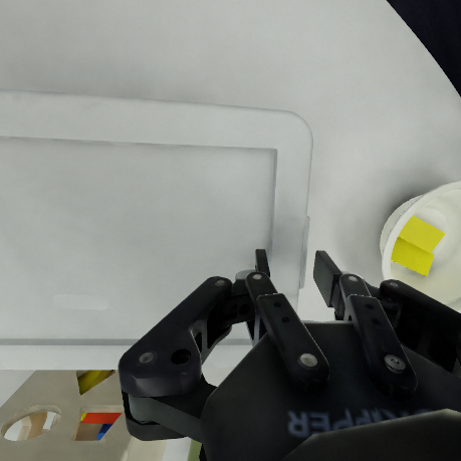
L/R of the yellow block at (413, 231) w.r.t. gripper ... Right.
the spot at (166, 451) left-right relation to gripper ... Left.
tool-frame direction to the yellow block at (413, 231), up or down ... Down.
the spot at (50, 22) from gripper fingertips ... 31 centimeters.
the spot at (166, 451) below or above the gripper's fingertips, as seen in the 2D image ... Below.
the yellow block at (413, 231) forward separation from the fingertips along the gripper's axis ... 11 centimeters.
